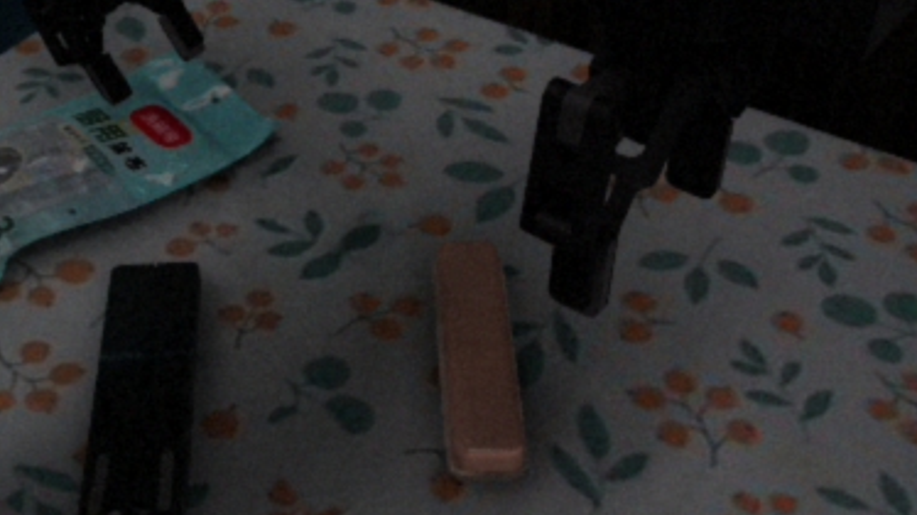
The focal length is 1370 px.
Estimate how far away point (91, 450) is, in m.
0.832
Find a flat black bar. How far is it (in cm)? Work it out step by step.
Position in the image: (163, 364)
Endpoints: (93, 407), (193, 414)
Span in pixels = sqrt((193 - 93)^2 + (414 - 407)^2) = 100 px
Actual span: about 6.3 cm
Depth = focal length * actual span / span in pixels = 1370 * 6.3 / 100 = 86.3 cm
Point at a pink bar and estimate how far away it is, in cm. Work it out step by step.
Position in the image: (476, 307)
Endpoints: (443, 358), (512, 353)
Span in pixels = sqrt((512 - 443)^2 + (358 - 353)^2) = 69 px
Actual span: about 4.3 cm
Depth = focal length * actual span / span in pixels = 1370 * 4.3 / 69 = 85.4 cm
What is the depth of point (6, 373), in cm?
90.5
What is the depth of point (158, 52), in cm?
119.1
